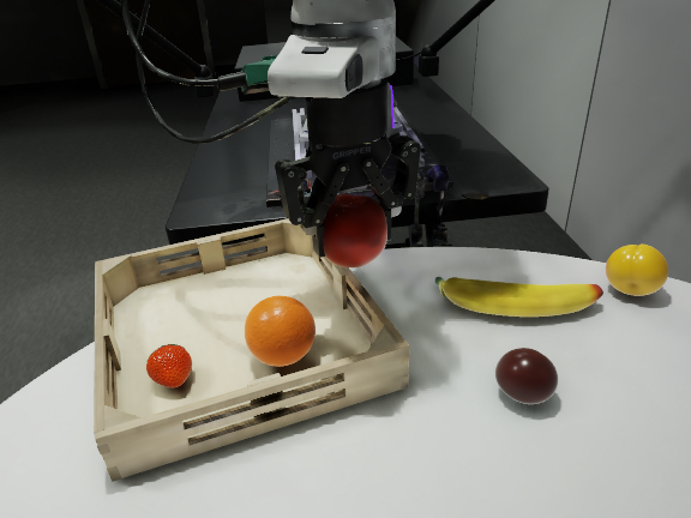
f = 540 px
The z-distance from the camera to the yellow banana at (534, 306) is 59.6cm.
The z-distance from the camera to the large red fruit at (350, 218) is 52.5cm.
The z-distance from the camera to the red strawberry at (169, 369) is 51.4cm.
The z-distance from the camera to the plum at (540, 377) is 48.6cm.
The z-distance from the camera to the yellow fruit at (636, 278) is 61.5cm.
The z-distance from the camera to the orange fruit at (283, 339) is 51.5cm.
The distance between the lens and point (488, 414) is 50.3cm.
